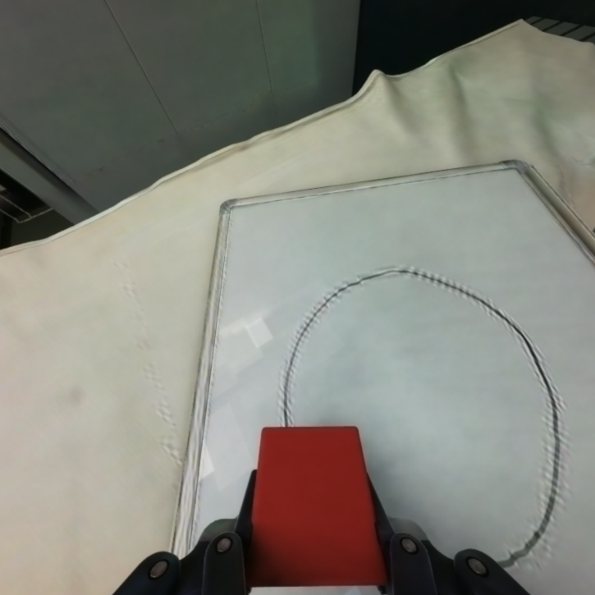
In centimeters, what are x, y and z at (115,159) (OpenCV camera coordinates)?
(-62.2, -47.1, 76.1)

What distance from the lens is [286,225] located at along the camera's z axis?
274 millimetres

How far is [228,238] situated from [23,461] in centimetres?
28.6

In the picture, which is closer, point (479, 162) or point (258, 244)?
point (258, 244)

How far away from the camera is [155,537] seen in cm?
16.0

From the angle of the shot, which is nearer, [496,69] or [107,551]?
[107,551]

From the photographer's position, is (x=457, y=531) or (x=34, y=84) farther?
(x=34, y=84)

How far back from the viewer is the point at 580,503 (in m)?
0.13

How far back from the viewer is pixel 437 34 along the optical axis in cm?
66.9

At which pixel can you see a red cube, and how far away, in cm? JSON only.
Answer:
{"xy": [329, 509], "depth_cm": 8.6}

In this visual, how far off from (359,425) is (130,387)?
219 mm

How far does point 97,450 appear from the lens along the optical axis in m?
0.19

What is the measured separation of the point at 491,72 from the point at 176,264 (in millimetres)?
649

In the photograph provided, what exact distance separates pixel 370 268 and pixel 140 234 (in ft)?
1.06

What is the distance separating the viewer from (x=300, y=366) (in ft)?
0.63

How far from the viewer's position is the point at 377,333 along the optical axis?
0.648 ft

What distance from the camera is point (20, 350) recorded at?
0.25 m

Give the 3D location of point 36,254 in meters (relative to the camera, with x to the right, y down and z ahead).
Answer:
(-0.379, -0.063, 0.322)
